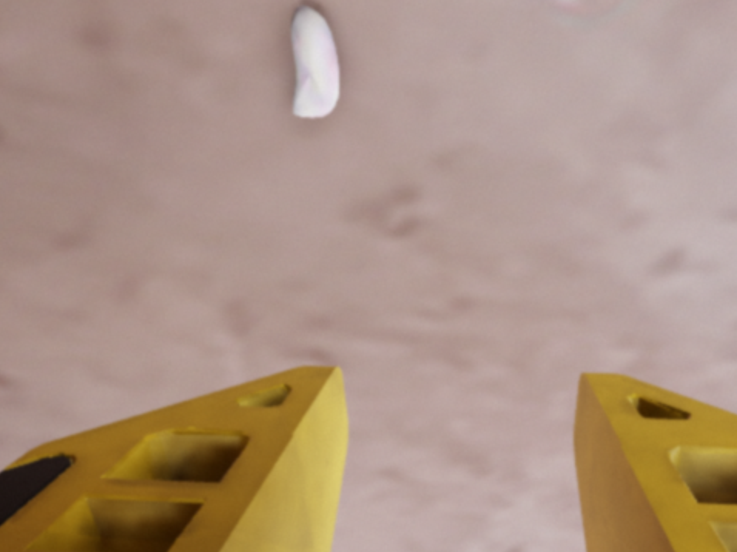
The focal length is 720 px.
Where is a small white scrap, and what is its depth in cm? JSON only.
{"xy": [316, 91], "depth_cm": 16.4}
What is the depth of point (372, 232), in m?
0.189
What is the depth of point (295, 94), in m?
0.166
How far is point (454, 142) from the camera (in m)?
0.174
